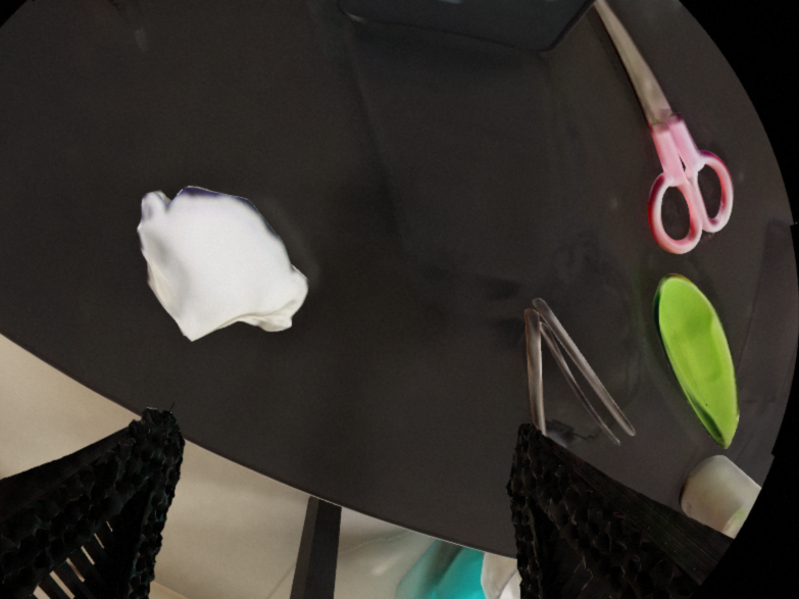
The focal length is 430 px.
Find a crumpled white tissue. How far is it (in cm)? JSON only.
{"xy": [236, 253], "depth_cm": 13.6}
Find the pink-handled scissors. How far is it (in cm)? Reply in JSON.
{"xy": [649, 101], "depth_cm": 12.8}
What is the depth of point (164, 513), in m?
0.096
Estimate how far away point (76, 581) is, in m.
0.060
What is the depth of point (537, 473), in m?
0.085
